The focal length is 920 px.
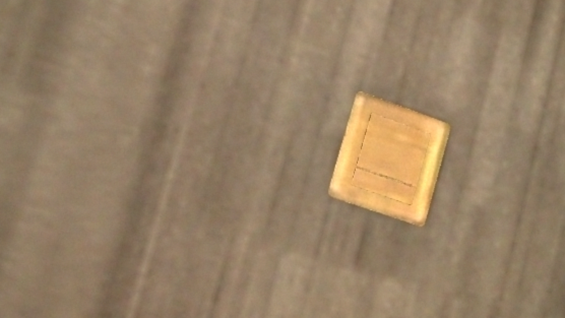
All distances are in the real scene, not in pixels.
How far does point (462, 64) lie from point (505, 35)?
68 mm

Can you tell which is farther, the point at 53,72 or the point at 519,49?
the point at 519,49

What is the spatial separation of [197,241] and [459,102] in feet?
1.121

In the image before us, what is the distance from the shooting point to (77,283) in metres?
0.920

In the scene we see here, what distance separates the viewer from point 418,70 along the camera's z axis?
1.041m

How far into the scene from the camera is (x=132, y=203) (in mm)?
940

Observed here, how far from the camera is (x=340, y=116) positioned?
101.1cm

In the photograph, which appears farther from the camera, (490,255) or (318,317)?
(490,255)

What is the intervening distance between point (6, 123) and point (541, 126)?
602mm

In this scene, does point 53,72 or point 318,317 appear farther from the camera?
point 318,317

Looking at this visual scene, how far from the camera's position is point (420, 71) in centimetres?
104.1

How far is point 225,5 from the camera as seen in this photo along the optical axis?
979 mm

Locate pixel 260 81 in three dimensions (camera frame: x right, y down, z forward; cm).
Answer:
(-2.3, -8.3, 98.6)

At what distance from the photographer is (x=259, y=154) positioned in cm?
98.1

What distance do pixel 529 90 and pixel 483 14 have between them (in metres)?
0.106

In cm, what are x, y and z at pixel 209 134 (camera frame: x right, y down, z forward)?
(-7.6, -2.6, 96.7)

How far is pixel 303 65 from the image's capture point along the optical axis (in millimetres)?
1001
